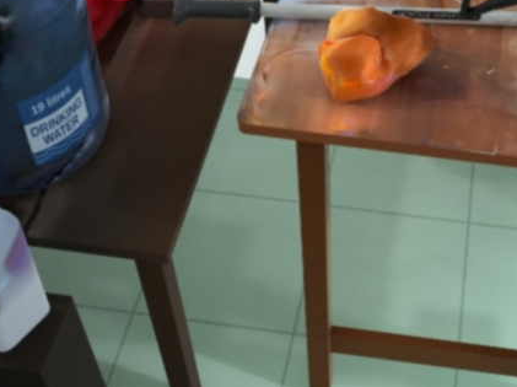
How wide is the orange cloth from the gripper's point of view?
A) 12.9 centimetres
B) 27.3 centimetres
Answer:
A
